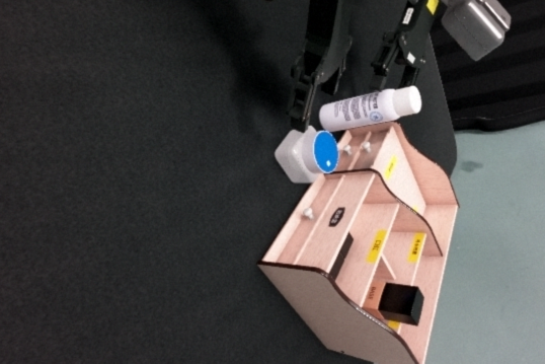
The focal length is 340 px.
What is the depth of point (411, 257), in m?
0.457
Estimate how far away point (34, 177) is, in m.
0.239
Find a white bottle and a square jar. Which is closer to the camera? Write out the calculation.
White bottle: at (347, 113), depth: about 48.3 cm
Square jar: at (287, 149), depth: about 41.7 cm
Compare the depths: 41.7 < 48.3
Closer to the camera: square jar
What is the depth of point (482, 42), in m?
0.241
